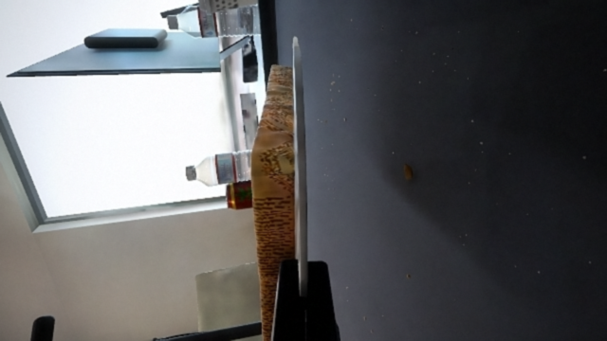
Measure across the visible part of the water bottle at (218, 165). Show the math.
Actual size ≈ 6.1 cm
Opposite edges: (217, 154), (222, 184)
Size in the image = √((222 − 217)² + (184 − 154)²) = 30 px
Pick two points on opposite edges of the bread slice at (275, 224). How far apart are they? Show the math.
Actual size ≈ 1.1 cm
Opposite edges: (254, 225), (295, 224)
Size in the image = √((295 − 254)² + (225 − 224)²) = 41 px
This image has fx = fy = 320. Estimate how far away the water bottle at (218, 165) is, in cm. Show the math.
Depth = focal length × actual size / size in the image = 320 × 6.1 / 30 = 65.1 cm
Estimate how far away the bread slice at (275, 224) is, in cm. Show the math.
Depth = focal length × actual size / size in the image = 320 × 1.1 / 41 = 8.6 cm
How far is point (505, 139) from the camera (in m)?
0.098
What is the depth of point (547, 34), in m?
0.081
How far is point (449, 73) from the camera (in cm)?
12.0
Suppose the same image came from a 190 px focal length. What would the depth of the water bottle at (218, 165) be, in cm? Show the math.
Depth = focal length × actual size / size in the image = 190 × 6.1 / 30 = 38.6 cm
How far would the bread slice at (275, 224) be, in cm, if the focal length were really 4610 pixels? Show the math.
Depth = focal length × actual size / size in the image = 4610 × 1.1 / 41 = 123.7 cm
